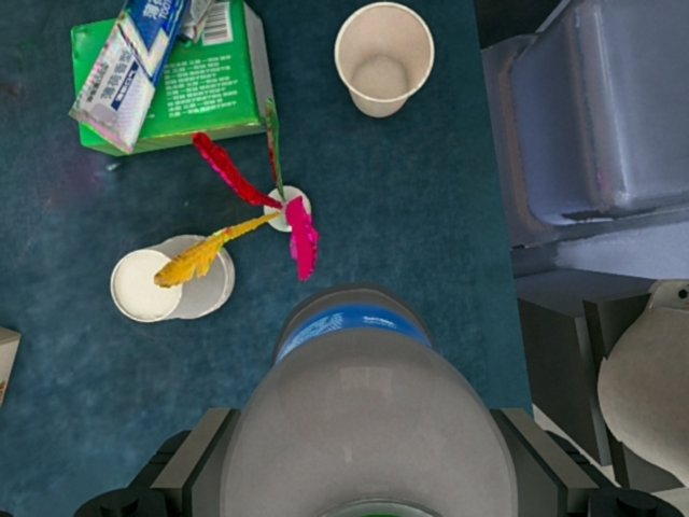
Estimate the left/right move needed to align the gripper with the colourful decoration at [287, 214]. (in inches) left by 2in
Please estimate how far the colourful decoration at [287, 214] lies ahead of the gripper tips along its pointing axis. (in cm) about 28cm
